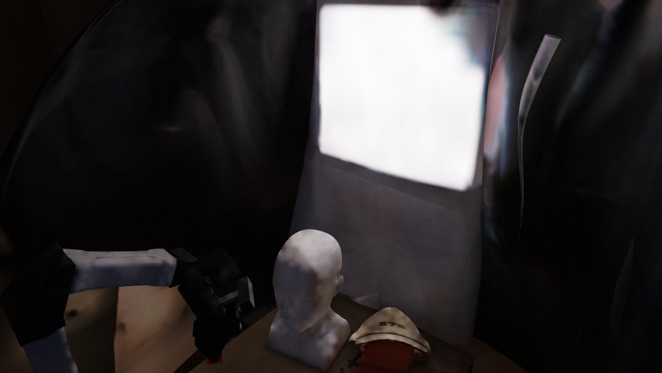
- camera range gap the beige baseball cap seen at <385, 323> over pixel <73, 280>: 14 inches
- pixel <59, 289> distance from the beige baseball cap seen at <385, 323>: 27 inches
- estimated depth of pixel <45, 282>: 24 inches
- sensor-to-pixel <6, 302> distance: 25 inches
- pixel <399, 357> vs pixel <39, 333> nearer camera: Pixel <39, 333>
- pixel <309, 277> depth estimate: 36 inches
